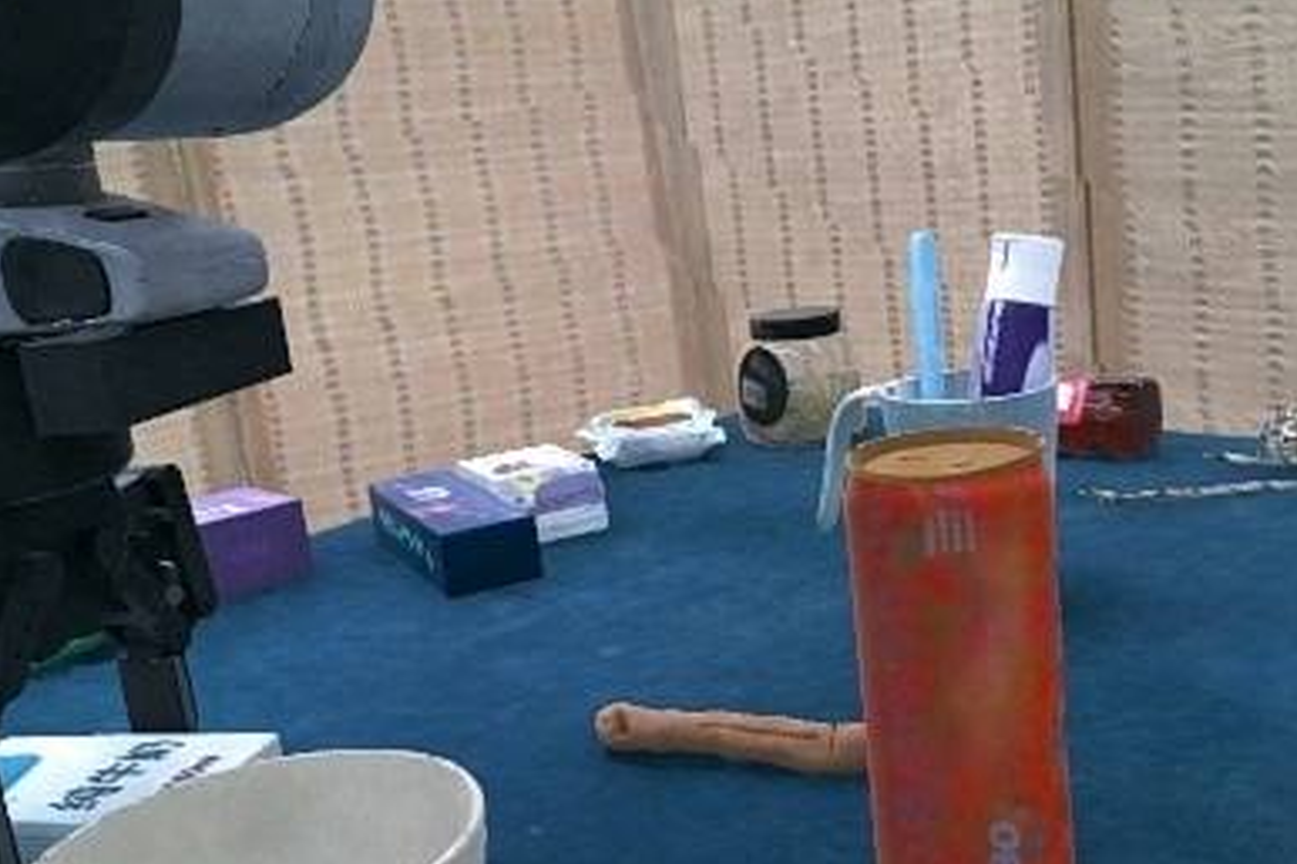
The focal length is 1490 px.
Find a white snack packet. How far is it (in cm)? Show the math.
Location: (633, 442)
Edge pixels: (595, 443), (712, 423)
Apparent size = sqrt((712 - 595)^2 + (443 - 423)^2) = 119 px
Real size ≈ 8.7 cm
Distance from the camera = focal length * real size / apparent size = 1490 * 8.7 / 119 = 108.9 cm
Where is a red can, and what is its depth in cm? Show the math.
Location: (966, 623)
Edge pixels: (860, 690), (1064, 678)
Apparent size = sqrt((1064 - 860)^2 + (690 - 678)^2) = 204 px
Real size ≈ 5.6 cm
Distance from the camera = focal length * real size / apparent size = 1490 * 5.6 / 204 = 40.9 cm
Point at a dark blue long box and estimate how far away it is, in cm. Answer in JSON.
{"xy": [478, 539], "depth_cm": 79.0}
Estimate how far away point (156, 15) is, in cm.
33.3
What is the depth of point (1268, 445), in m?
0.906
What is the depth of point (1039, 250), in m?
0.668
